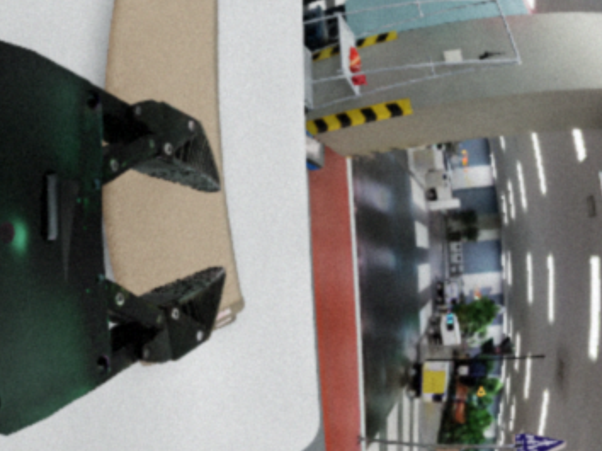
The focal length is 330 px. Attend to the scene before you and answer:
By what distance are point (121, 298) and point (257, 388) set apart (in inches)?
14.75

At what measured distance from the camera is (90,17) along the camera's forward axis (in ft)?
0.78

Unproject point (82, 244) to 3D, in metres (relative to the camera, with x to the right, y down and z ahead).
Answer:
(-0.054, 0.004, 0.069)

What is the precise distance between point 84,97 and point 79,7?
29.2cm

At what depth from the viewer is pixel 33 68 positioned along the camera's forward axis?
0.05 m

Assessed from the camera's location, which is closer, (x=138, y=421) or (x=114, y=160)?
(x=114, y=160)

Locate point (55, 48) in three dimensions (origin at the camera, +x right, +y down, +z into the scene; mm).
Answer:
(-226, -160, 209)

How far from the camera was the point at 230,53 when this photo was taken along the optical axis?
0.43m

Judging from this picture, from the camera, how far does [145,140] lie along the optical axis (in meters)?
0.11

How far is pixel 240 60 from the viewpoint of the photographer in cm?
45.0

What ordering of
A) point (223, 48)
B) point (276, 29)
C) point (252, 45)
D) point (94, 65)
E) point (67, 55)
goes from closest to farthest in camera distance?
point (67, 55)
point (94, 65)
point (223, 48)
point (252, 45)
point (276, 29)

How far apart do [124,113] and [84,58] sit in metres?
0.23

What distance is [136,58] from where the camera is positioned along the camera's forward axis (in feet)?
0.91

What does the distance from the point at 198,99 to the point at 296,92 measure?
0.28m

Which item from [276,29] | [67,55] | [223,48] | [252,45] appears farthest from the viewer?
[276,29]

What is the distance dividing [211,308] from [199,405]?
0.763ft

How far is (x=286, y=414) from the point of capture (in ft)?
1.51

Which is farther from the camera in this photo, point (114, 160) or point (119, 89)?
point (119, 89)

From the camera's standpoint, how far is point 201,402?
0.33m

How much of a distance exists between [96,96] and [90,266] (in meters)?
0.04

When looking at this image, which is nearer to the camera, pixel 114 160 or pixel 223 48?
pixel 114 160

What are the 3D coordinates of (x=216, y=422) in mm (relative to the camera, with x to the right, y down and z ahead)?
(-107, 235, 337)

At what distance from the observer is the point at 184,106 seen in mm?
343
